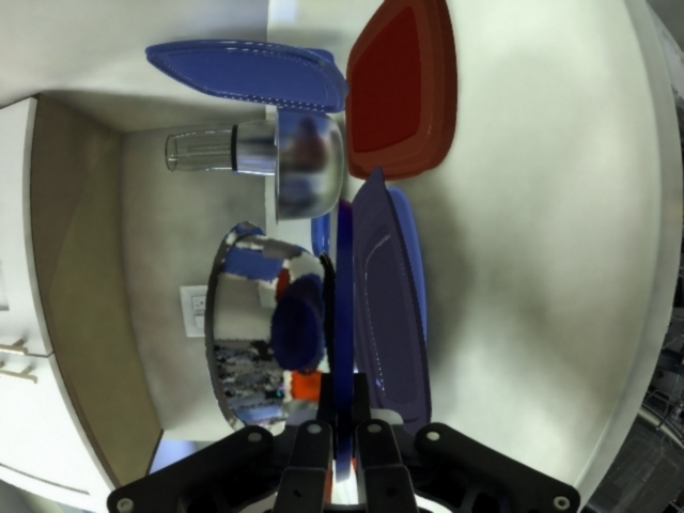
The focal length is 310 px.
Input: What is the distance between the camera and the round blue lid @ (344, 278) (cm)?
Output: 12.2 cm
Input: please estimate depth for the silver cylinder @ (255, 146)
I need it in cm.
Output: 49.1 cm
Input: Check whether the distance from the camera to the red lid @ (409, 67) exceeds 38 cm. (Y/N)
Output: N
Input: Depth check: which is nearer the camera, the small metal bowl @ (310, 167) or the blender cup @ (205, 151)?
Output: the small metal bowl
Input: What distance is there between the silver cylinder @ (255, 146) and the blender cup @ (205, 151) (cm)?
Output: 9.3 cm
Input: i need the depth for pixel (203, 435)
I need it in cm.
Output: 69.7 cm
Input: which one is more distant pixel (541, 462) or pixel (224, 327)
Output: pixel (224, 327)
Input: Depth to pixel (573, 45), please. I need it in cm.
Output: 7.1 cm
